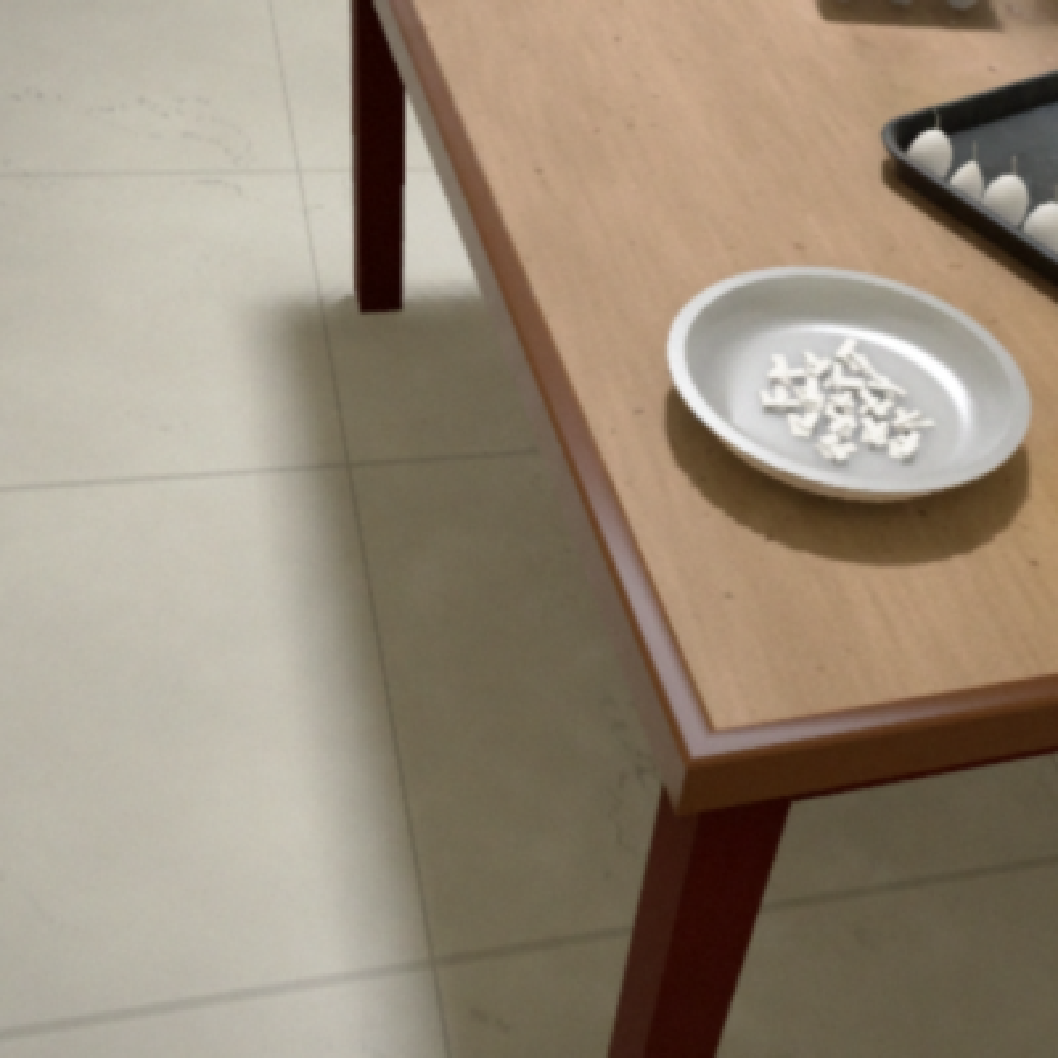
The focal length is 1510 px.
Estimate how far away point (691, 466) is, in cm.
83.4
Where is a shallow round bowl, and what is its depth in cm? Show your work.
Location: (916, 329)
Opposite edges: (669, 340), (1025, 429)
Apparent size = sqrt((1025 - 669)**2 + (429 - 340)**2) = 367 px
True size ~ 20.7 cm
Distance from the camera = focal length * true size / apparent size = 1510 * 20.7 / 367 = 85.2 cm
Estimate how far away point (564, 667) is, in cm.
142.8
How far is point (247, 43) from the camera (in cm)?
224.2
